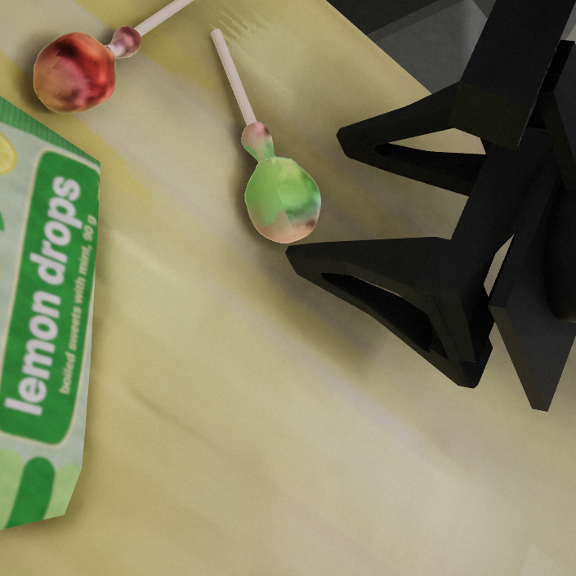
Q: Would the green lollipop at (270, 198) be farther from the viewpoint than the point at (539, 84)? Answer yes or no.
A: yes
Q: please estimate depth for the red lollipop at (83, 82)
In m, please.
A: approx. 0.537 m
Q: the depth at the point at (430, 338) (m)?
A: approx. 0.569 m
